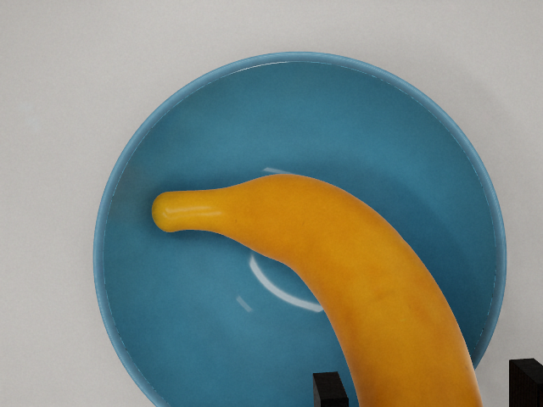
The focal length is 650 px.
point-to-point distance the spot at pixel (110, 10)–the yellow banana near (366, 300):
185 mm
the yellow banana near (366, 300) range from camera:
213 mm
the spot at pixel (162, 24) distance to camera:
302 mm
distance between the spot at pixel (162, 24) and the spot at pixel (228, 112):
71 mm
the spot at pixel (228, 112) camera depth:
261 mm
